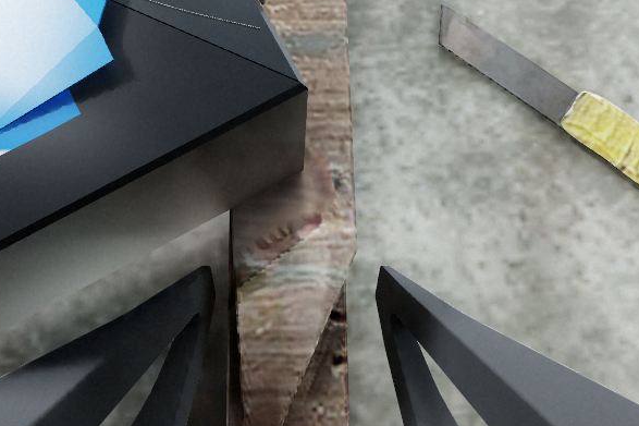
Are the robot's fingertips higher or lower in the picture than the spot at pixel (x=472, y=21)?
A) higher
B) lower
B)
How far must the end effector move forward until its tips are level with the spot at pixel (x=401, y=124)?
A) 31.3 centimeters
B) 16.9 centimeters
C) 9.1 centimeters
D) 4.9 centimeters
D)
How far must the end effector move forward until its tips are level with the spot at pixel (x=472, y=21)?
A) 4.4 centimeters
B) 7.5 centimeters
B)
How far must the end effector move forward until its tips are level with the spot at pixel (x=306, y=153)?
1.1 centimeters
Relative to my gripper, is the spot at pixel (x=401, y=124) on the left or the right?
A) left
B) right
B)
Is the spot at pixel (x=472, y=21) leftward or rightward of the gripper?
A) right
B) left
A)
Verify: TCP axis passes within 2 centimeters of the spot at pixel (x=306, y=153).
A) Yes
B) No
B)
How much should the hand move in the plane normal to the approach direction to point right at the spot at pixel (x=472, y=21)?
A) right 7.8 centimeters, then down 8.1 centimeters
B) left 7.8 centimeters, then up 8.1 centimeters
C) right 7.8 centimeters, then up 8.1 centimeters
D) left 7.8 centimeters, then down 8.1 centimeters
C)
